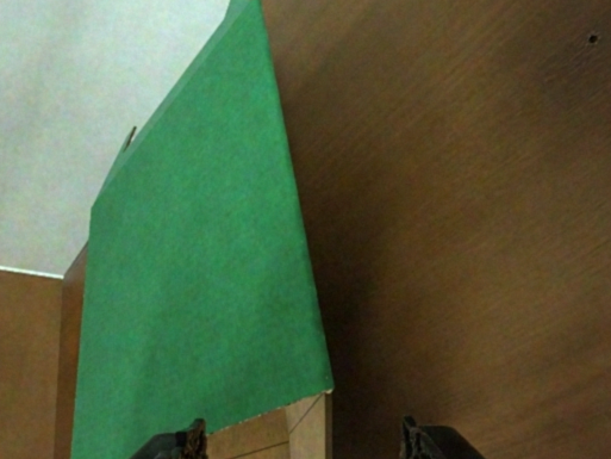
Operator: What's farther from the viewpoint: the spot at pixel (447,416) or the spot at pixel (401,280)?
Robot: The spot at pixel (401,280).
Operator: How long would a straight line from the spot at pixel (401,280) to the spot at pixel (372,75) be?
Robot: 13.0 centimetres.
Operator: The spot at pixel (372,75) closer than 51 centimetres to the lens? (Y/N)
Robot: Y.
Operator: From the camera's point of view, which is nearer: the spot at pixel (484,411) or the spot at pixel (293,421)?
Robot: The spot at pixel (484,411).
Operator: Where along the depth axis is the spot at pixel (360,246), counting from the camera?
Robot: 25.0 centimetres.
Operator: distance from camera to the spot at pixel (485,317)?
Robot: 18.9 centimetres.
